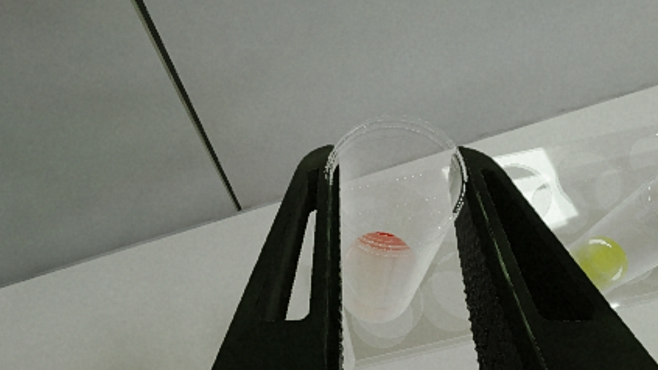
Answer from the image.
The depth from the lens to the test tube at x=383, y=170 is 5.4 inches.
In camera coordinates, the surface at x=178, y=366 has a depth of 11.3 inches.
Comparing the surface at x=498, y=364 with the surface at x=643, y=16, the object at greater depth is the surface at x=643, y=16.
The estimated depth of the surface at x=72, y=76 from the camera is 7.3 inches.
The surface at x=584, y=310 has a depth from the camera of 3.2 inches.
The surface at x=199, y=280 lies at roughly 12.0 inches from the camera.
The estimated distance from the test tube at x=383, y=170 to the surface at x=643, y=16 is 8.7 inches.
